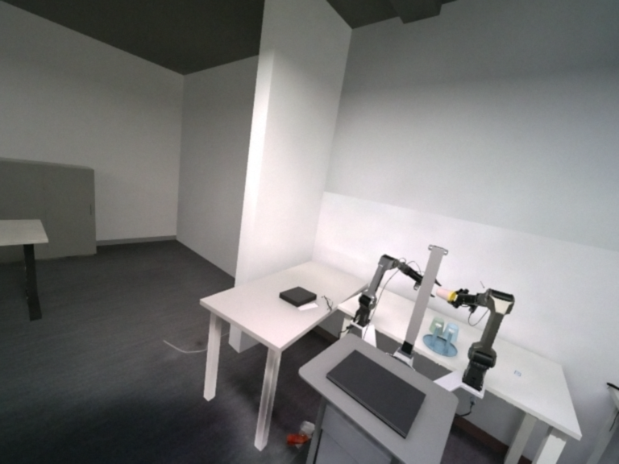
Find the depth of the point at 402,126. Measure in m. 1.91 metres
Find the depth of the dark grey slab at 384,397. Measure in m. 0.91 metres
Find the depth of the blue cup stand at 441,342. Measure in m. 1.45 metres
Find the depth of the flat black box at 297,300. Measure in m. 1.59 metres
